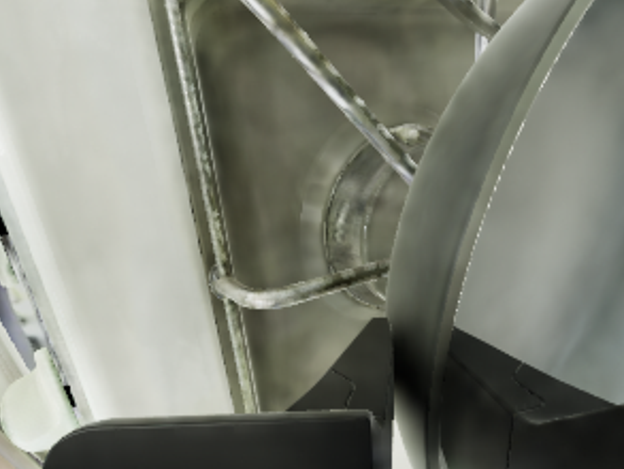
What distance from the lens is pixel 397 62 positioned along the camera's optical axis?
216 millimetres

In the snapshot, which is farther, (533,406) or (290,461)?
(533,406)

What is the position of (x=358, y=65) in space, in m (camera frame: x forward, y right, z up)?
(0.207, 0.023, 0.075)

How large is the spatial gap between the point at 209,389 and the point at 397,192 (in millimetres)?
117

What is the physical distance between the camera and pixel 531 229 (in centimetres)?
15.5

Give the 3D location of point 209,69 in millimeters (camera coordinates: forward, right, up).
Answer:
(179, -38, 61)

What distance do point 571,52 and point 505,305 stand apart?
3.42 inches

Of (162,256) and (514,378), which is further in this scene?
(162,256)

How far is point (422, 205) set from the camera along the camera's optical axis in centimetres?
9.1

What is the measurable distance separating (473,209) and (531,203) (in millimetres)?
94

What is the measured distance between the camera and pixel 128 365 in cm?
15.6

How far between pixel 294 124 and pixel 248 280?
7.3cm

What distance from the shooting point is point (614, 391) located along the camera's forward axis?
0.631 ft

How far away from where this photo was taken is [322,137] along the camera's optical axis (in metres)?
0.207

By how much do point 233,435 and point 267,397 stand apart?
0.202 metres

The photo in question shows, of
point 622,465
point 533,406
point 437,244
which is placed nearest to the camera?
point 622,465

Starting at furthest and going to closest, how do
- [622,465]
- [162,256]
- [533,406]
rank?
1. [162,256]
2. [533,406]
3. [622,465]

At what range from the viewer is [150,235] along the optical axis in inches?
6.18

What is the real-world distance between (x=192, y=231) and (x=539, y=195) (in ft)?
0.416

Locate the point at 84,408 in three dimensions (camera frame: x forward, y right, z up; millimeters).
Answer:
(188, -98, -76)

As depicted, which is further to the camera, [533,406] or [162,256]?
[162,256]

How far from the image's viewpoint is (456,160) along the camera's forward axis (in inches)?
3.25

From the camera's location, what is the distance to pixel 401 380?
93 millimetres
